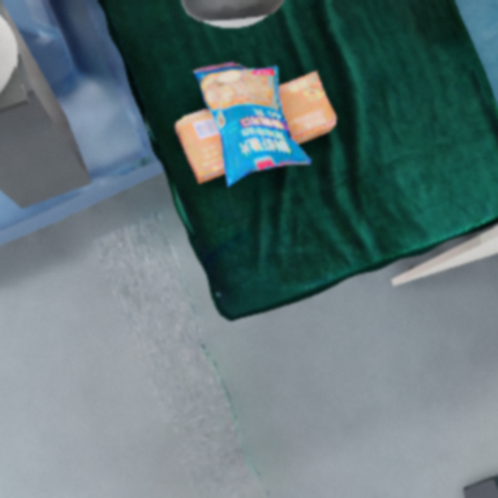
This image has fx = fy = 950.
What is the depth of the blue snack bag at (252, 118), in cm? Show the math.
Actual span ~ 16.4 cm
Edge pixels: (236, 62), (267, 167)
Span in the image = sqrt((267 - 236)**2 + (167 - 62)**2) = 109 px
Distance = focal length * actual span / span in the image = 950 * 16.4 / 109 = 142.9 cm
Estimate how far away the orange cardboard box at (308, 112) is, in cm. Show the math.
Actual span ~ 9.1 cm
Edge pixels: (295, 79), (318, 136)
Span in the image = sqrt((318 - 295)**2 + (136 - 79)**2) = 61 px
Distance = focal length * actual span / span in the image = 950 * 9.1 / 61 = 141.7 cm
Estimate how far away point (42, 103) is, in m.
1.29
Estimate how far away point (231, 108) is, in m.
1.34
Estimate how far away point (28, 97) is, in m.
1.22
